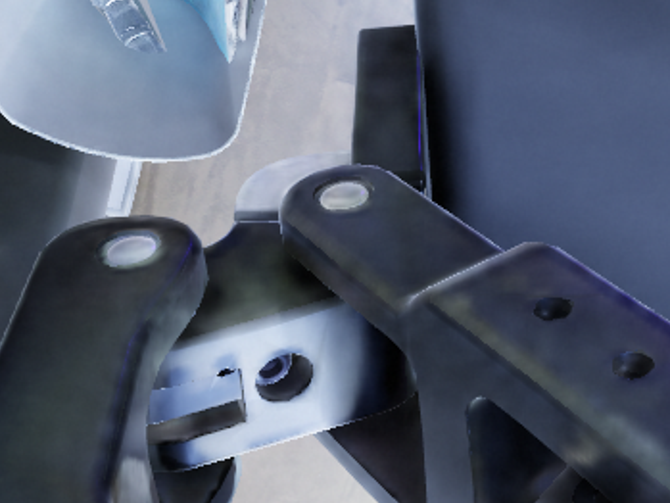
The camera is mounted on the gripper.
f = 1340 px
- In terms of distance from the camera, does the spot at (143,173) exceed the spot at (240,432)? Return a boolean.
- True
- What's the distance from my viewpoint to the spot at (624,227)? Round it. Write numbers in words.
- Six inches
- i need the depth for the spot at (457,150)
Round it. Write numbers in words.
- Six inches
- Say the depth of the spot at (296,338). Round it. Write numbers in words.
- Five inches
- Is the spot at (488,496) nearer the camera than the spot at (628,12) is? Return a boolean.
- True
